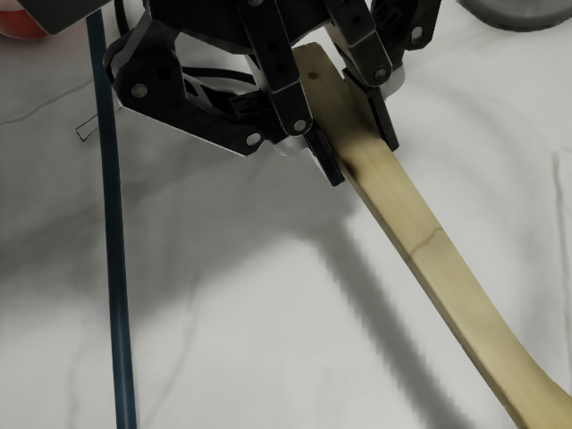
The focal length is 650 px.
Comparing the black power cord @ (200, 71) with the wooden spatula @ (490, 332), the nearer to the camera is the wooden spatula.
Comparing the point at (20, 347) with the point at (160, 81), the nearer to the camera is the point at (160, 81).
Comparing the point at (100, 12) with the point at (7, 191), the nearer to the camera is the point at (100, 12).
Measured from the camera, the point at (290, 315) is 338 mm away.
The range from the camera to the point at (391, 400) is 312 mm.
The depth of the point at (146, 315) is 347 mm.
